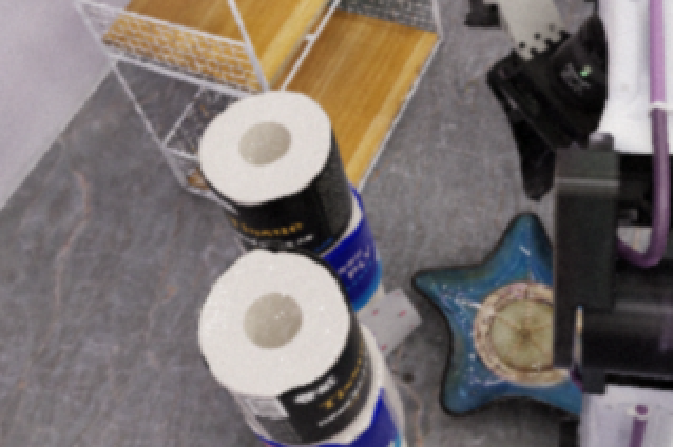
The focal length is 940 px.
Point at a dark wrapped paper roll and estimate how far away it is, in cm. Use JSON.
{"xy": [321, 372], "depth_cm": 57.4}
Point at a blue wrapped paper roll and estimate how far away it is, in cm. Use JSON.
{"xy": [380, 416], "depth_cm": 66.9}
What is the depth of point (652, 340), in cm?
45.3
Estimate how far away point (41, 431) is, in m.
0.958
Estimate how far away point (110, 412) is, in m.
0.953
